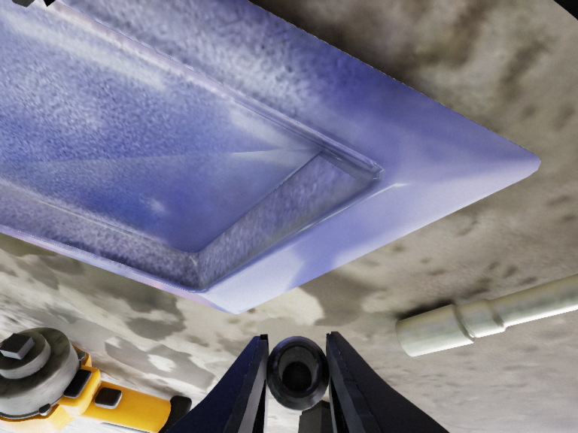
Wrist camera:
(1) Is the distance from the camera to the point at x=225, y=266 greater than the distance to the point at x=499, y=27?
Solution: Yes
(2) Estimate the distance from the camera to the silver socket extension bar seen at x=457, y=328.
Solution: 0.130 metres
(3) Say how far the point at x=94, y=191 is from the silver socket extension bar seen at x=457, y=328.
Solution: 0.198 metres
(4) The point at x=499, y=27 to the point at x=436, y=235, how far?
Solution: 0.080 metres
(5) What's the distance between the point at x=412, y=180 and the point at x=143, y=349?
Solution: 0.318 metres
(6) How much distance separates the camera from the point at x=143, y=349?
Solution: 0.268 metres
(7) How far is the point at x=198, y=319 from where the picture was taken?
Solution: 0.206 metres
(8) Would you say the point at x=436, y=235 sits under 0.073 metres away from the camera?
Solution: No
